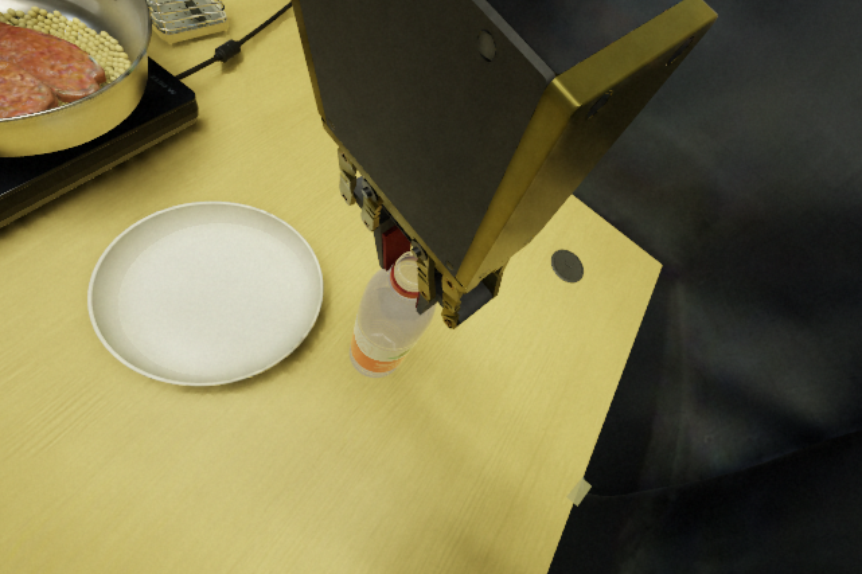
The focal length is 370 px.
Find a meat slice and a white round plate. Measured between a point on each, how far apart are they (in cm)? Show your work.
Meat slice: pixel (74, 62), depth ~ 38.8 cm
White round plate: pixel (233, 289), depth ~ 42.2 cm
Offset across the image ~ 27.5 cm
Depth offset = 42.2 - 38.8 = 3.4 cm
Total distance = sqrt(offset across the image**2 + depth offset**2) = sqrt(27.5**2 + 3.4**2) = 27.7 cm
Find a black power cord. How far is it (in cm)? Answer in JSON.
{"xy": [229, 50], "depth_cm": 51.5}
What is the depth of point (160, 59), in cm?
50.6
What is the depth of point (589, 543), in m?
0.828
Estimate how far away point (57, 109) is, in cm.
30.7
